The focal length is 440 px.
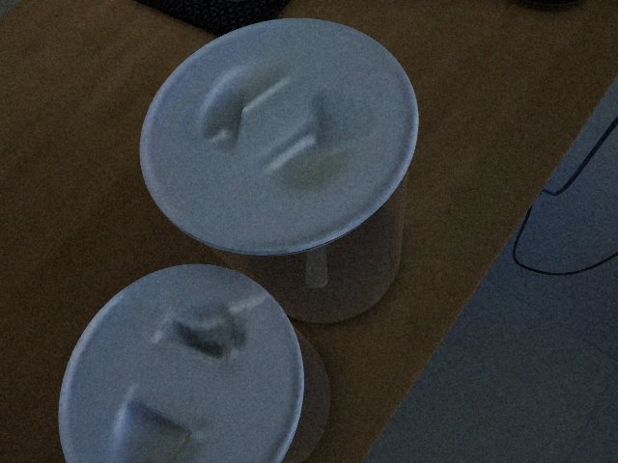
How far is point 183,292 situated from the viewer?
20.4 centimetres

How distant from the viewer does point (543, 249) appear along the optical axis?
1.141 metres

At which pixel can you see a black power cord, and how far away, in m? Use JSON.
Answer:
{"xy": [598, 144], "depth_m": 0.563}

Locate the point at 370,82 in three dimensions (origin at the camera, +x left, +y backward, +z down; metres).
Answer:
(-0.027, -0.193, -0.065)

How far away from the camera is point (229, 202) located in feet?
0.585

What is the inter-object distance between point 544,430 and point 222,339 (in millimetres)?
1037

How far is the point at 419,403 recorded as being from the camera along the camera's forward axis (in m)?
1.036

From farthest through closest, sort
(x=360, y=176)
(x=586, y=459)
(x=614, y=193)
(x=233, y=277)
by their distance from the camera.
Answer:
(x=614, y=193) → (x=586, y=459) → (x=233, y=277) → (x=360, y=176)

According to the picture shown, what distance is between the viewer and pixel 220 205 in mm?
178

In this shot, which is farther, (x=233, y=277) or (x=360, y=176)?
(x=233, y=277)

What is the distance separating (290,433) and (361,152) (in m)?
0.115

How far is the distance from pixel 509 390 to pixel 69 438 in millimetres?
1047

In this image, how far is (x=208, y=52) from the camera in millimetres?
214

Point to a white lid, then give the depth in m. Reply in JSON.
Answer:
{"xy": [283, 149], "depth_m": 0.185}

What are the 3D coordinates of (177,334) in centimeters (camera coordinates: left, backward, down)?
(6.0, -20.0, 4.7)

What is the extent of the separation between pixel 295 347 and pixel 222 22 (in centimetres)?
38.1

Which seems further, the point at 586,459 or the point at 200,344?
the point at 586,459

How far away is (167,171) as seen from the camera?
18.9cm

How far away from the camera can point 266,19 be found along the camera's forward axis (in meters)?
0.442
